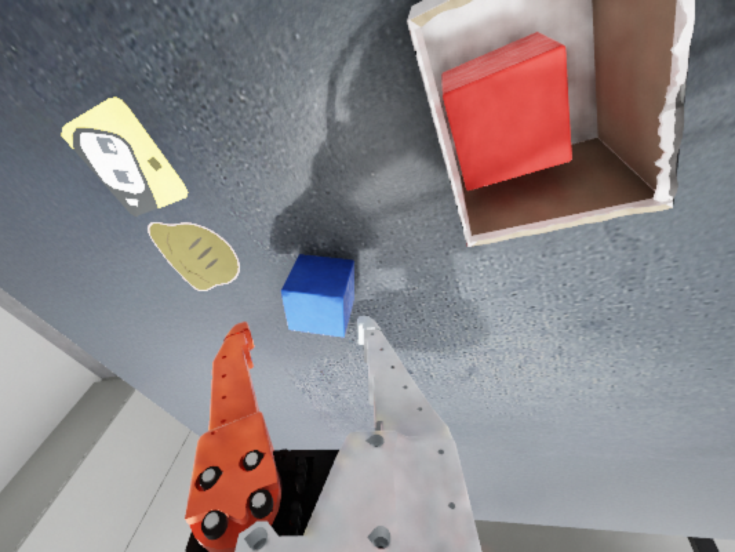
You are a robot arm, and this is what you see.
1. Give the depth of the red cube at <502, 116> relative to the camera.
~9.4 centimetres
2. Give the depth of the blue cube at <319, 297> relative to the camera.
~15.5 centimetres
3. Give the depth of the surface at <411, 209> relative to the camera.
~15.2 centimetres
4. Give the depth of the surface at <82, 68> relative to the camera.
~13.3 centimetres
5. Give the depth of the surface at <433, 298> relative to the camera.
~18.5 centimetres
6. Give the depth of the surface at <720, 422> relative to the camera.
~21.6 centimetres
